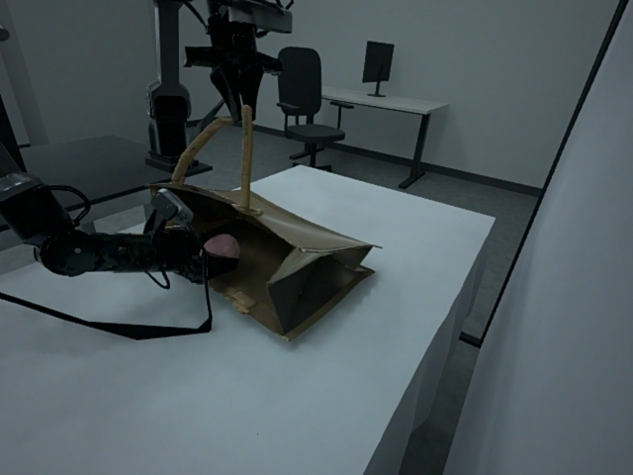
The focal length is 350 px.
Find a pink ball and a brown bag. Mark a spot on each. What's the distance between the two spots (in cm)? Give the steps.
Pink ball: at (230, 244), depth ≈ 57.6 cm
Brown bag: at (318, 265), depth ≈ 61.9 cm
Difference across the image ≈ 15.2 cm
Depth difference = 61.9 - 57.6 = 4.3 cm
Straight-line distance = sqrt(difference across the image^2 + depth difference^2) = sqrt(15.2^2 + 4.3^2) = 15.8 cm
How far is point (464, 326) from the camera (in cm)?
167.4
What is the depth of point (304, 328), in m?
0.521
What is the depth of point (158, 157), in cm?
90.4
